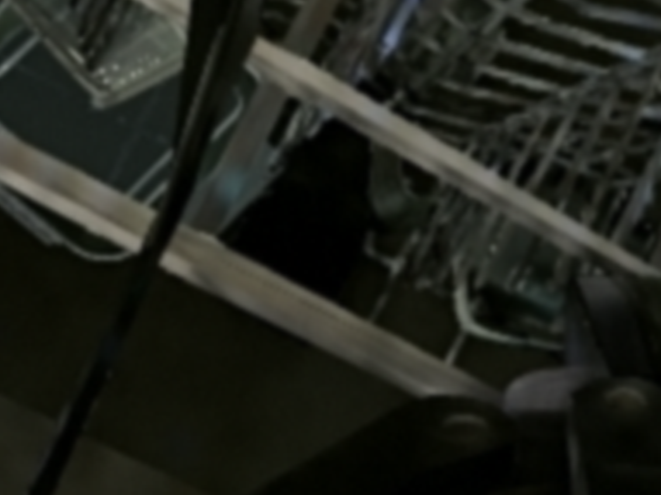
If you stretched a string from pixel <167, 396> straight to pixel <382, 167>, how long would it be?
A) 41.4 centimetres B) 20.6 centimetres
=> B
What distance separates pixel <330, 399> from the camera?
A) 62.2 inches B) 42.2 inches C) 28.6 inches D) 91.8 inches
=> C
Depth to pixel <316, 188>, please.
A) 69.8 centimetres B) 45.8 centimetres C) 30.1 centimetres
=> A
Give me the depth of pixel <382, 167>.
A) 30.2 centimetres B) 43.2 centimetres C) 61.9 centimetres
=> C
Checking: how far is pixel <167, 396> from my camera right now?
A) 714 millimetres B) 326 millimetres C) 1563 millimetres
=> A
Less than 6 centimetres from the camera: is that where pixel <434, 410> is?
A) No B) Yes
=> A
